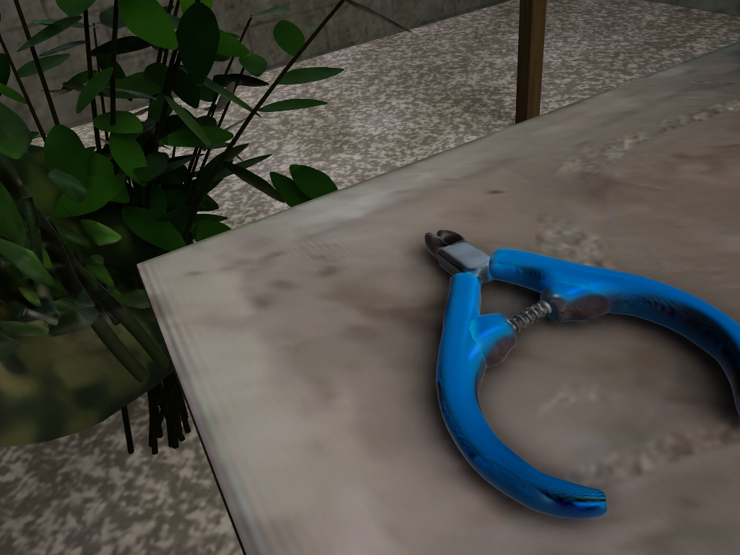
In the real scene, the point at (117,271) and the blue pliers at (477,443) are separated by 33in, point to point.
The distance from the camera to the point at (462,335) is 6in.
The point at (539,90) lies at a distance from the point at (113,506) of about 70in.
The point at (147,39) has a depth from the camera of 27in.
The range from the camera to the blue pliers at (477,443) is 5in.
